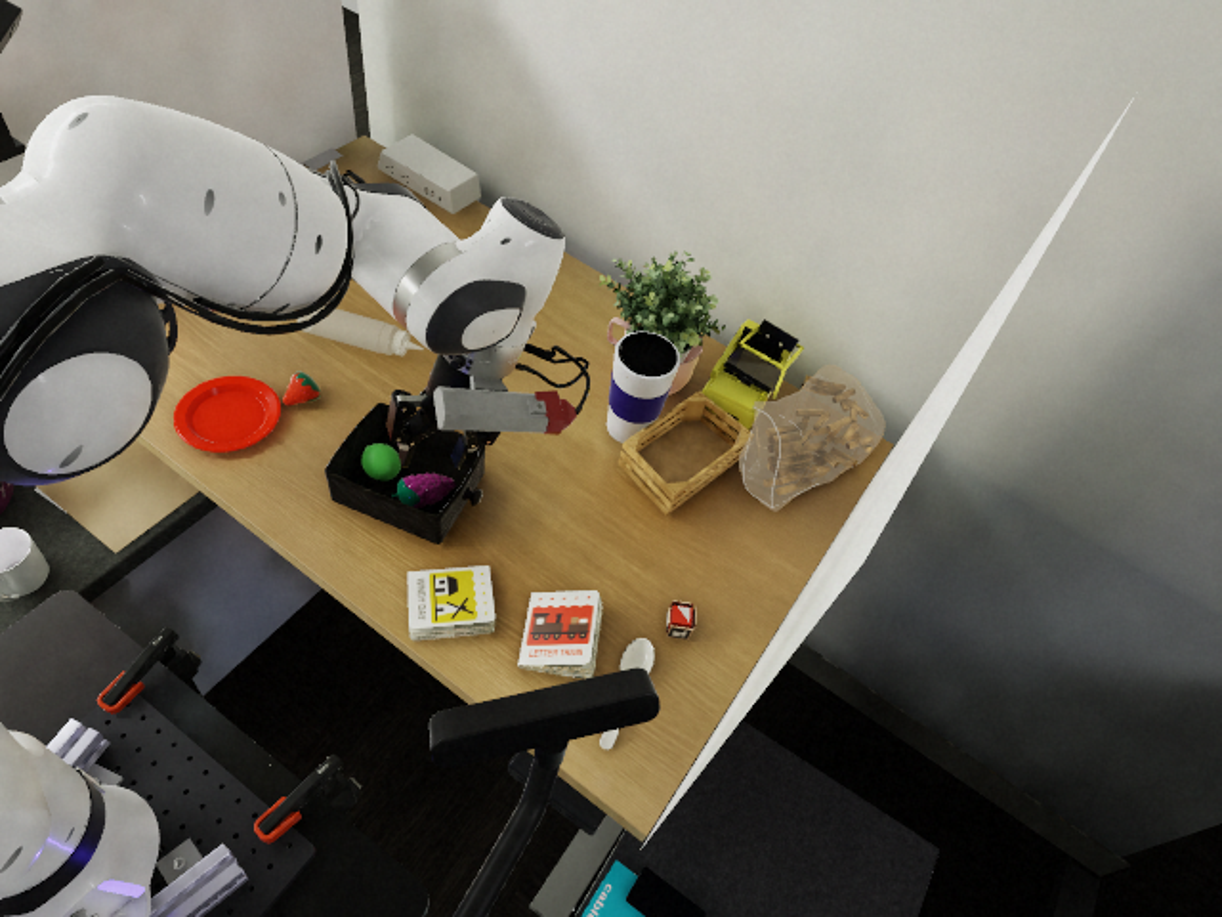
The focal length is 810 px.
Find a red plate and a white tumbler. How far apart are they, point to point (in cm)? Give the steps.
Red plate: pixel (226, 421), depth ~ 112.8 cm
White tumbler: pixel (631, 392), depth ~ 111.0 cm
Difference across the image ~ 56.7 cm
Depth difference = 112.8 - 111.0 = 1.8 cm
Distance = sqrt(difference across the image**2 + depth difference**2) = sqrt(56.7**2 + 1.8**2) = 56.7 cm
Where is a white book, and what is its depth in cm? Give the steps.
Position in the image: (566, 619)
Edges: (555, 674), (565, 592)
Size in pixels = sqrt((565 - 555)**2 + (674 - 592)**2) = 83 px
True size ~ 10.1 cm
Depth = focal length * true size / size in pixels = 810 * 10.1 / 83 = 98.6 cm
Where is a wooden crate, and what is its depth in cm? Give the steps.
Position in the image: (684, 436)
Edges: (660, 418), (710, 482)
Size in pixels = sqrt((710 - 660)**2 + (482 - 418)**2) = 81 px
True size ~ 12.0 cm
Depth = focal length * true size / size in pixels = 810 * 12.0 / 81 = 120.0 cm
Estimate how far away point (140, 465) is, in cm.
130.4
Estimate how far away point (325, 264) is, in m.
0.523
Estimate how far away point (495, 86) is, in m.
1.386
